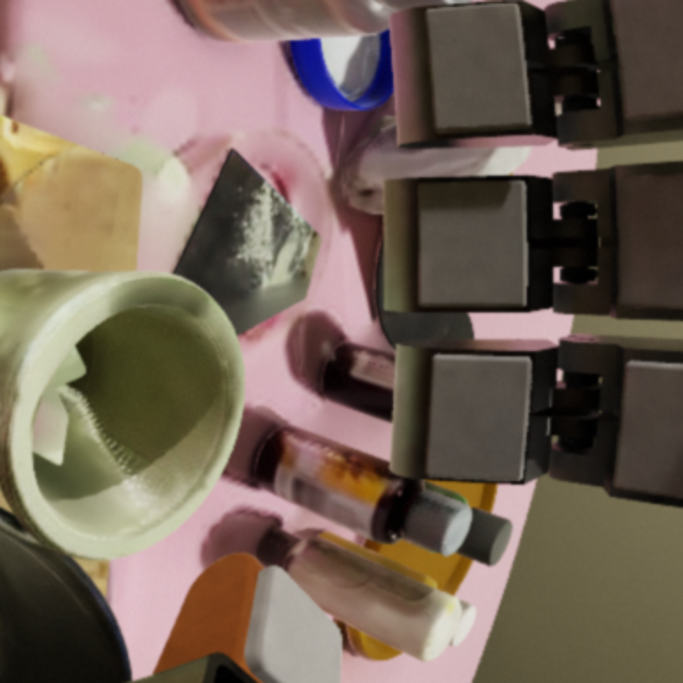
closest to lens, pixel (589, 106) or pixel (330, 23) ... pixel (589, 106)
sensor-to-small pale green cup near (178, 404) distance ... 0.202 m
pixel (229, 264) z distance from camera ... 0.282 m
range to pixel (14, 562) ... 0.193 m
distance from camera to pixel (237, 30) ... 0.230 m
